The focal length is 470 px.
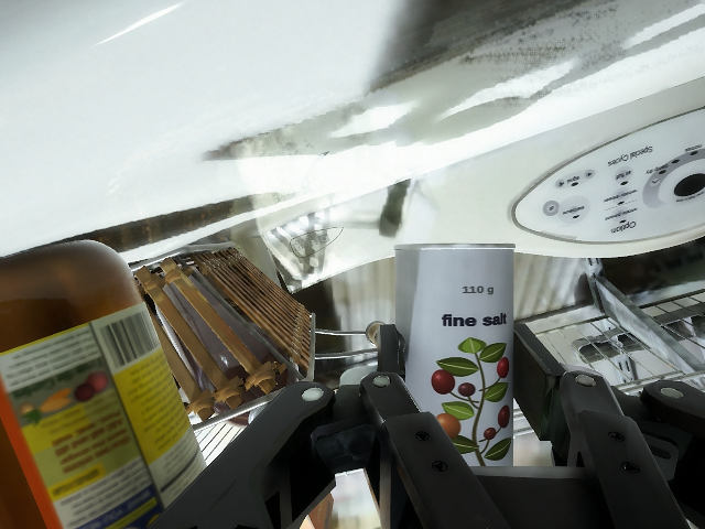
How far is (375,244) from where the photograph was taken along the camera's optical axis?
508 millimetres

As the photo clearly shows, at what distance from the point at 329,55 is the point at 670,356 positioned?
0.639m

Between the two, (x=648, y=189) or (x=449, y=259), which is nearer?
(x=449, y=259)

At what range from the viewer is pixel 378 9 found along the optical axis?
0.205 feet

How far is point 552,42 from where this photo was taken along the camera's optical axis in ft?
0.323

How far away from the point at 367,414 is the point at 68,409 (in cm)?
8.7

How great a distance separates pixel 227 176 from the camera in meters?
0.131

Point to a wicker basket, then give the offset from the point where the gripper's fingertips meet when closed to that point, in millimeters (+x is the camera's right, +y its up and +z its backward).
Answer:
(274, 313), offset (-94, -7, -187)

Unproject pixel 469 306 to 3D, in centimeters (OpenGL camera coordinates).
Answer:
(3.6, -1.3, -14.4)

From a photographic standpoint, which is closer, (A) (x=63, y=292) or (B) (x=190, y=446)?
(A) (x=63, y=292)

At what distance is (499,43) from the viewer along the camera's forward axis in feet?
0.268

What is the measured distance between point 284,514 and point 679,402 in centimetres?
9.4

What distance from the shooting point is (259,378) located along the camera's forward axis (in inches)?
10.62

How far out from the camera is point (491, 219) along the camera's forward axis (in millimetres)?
495

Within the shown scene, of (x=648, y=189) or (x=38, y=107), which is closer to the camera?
(x=38, y=107)

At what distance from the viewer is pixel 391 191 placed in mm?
480

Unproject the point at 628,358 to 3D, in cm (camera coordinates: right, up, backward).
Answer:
(46.2, -15.8, -78.6)

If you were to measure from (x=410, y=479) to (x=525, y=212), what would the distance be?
449 mm
